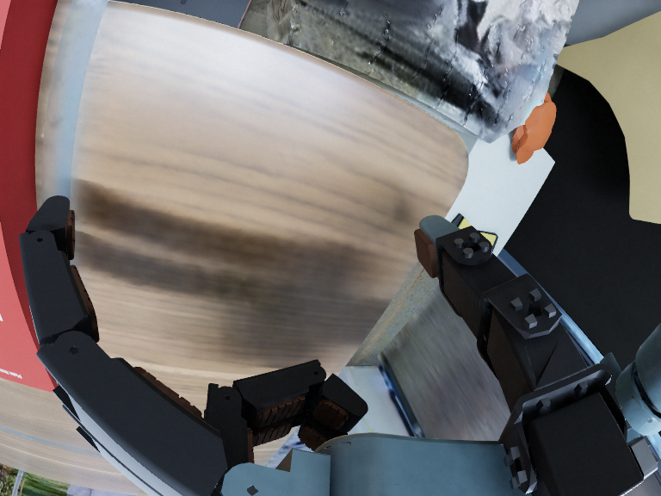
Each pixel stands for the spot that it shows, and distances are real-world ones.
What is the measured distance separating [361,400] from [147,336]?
0.140m

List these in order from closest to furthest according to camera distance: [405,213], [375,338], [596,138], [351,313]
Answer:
[405,213] < [351,313] < [596,138] < [375,338]

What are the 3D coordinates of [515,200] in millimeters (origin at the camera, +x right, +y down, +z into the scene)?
(711, -184, 1041)

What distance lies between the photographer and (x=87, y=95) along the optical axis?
0.300 ft

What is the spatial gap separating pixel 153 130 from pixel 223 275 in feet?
0.281

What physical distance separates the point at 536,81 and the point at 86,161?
1.053 metres

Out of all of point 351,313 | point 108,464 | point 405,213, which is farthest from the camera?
point 108,464

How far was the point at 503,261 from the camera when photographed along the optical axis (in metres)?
1.328

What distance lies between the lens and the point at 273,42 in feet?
0.350

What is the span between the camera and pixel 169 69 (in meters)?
0.099

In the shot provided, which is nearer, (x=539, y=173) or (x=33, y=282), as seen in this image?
(x=33, y=282)

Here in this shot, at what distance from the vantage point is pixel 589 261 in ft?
3.047

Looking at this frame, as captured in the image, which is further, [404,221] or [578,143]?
[578,143]

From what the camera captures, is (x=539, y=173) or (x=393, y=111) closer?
(x=393, y=111)

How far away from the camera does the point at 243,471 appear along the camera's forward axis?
5.2 centimetres

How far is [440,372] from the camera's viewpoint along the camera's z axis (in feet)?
4.795

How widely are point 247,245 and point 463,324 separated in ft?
4.971

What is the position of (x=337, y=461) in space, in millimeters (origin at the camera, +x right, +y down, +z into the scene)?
(2, 50, 61)

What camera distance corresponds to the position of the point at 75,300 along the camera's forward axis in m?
0.063

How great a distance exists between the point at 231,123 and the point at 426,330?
169.4 cm

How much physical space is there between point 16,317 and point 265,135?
0.529 feet

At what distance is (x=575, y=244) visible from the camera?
0.999 metres

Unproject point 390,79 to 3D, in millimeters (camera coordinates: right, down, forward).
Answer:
(136, -382, 626)
